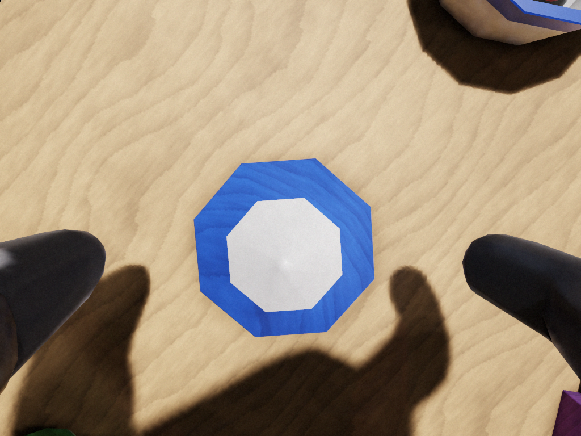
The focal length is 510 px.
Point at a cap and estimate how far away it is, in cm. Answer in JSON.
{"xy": [292, 258], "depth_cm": 9.3}
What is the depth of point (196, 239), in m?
0.108
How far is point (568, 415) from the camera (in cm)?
13.1
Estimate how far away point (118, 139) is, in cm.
12.7
